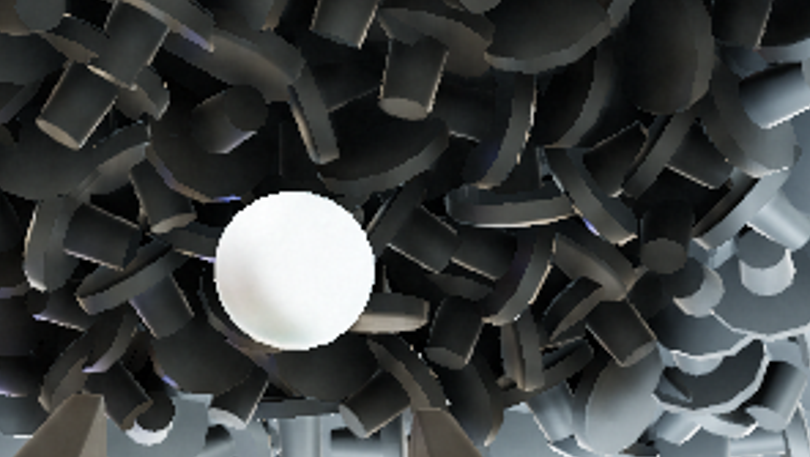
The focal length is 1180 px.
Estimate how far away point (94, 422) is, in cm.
10.3
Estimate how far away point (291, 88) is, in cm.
11.9
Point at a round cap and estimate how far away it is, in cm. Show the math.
Position in the image: (307, 283)
Edge pixels: (216, 270), (372, 270)
Size in pixels = 372 - 216 = 156 px
Physical size ≈ 1.5 cm
Depth = focal length · physical size / size in pixels = 1180 · 1.5 / 156 = 11.3 cm
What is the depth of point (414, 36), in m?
0.117
